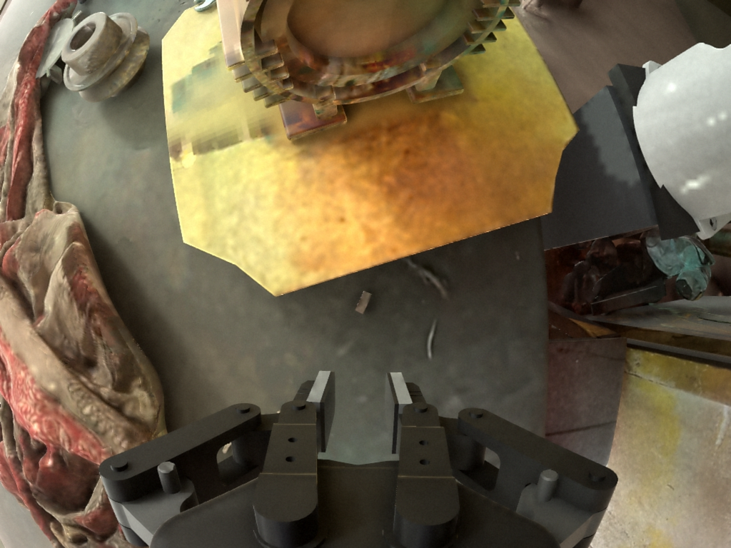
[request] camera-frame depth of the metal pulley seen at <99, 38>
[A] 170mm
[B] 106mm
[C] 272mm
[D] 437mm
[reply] [A]
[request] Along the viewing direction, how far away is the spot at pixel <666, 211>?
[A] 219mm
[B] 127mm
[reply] [A]
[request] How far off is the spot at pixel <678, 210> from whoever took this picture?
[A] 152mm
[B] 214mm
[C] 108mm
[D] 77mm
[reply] [B]
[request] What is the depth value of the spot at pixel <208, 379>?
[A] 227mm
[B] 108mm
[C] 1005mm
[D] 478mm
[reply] [A]
